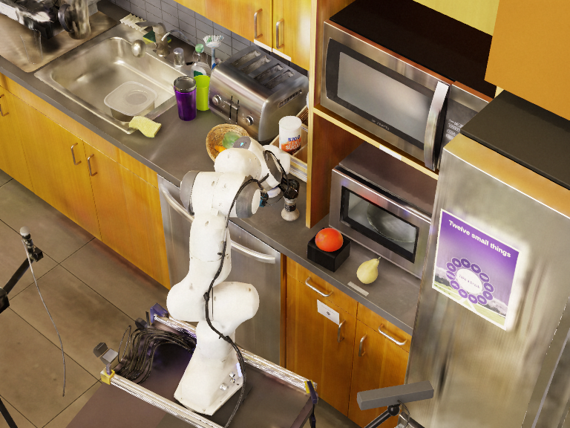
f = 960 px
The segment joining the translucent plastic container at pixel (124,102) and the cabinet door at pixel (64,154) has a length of 0.40 m.
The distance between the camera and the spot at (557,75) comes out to 2.08 m.
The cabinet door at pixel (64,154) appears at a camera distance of 3.98 m.
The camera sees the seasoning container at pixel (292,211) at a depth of 3.25 m.
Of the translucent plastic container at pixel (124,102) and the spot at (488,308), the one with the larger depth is the translucent plastic container at pixel (124,102).
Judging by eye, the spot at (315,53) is 2.74 m from the camera.
